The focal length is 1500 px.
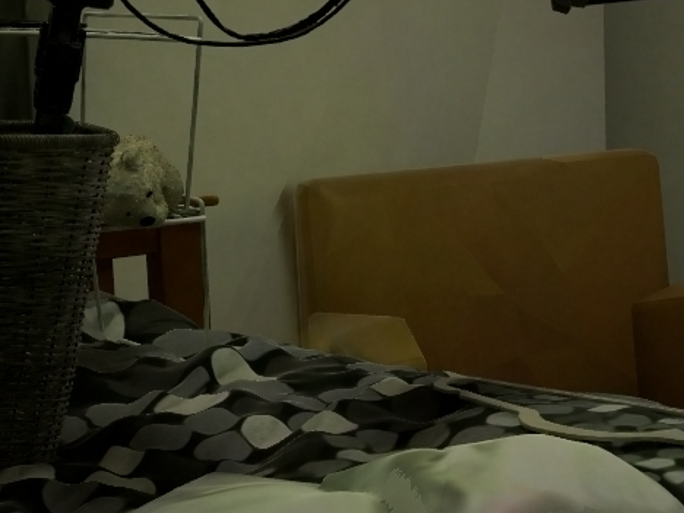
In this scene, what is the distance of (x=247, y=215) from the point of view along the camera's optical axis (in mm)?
3068

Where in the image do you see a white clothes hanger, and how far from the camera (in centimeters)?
[532,415], 117.0 centimeters

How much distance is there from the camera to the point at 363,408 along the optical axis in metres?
1.283

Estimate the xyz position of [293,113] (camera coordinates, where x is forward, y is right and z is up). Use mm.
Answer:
(3129, -102, 299)

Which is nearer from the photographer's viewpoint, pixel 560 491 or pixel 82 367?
pixel 560 491

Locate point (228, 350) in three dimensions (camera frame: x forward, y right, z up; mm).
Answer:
(1521, -115, -95)

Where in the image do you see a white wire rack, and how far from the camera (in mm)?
(176, 212), 1618 mm

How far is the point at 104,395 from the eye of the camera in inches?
56.22

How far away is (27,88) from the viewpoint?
9.069 feet

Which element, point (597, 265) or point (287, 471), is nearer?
point (287, 471)

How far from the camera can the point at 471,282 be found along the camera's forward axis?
9.894 feet

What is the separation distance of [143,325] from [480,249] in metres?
1.306

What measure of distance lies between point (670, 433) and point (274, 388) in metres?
0.431

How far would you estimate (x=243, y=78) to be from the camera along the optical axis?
119.73 inches

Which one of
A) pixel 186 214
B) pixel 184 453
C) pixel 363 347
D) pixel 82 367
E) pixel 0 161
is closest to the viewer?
pixel 0 161

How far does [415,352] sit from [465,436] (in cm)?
129.5

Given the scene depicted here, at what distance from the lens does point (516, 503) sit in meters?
0.767

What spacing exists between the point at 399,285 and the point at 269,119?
1.457ft

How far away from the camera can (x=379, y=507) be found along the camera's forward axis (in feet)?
2.816
